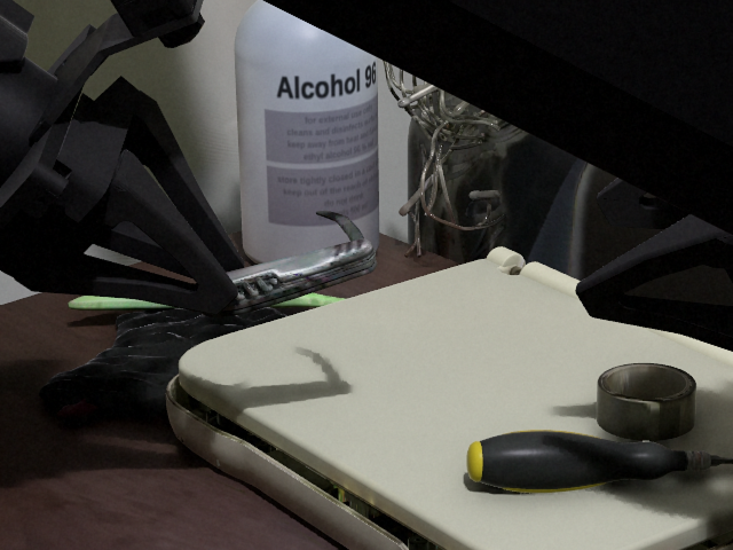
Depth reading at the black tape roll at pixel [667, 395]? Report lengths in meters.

0.944 metres

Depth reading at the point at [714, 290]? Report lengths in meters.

1.087 metres

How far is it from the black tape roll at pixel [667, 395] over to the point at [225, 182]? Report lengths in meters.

0.493 metres

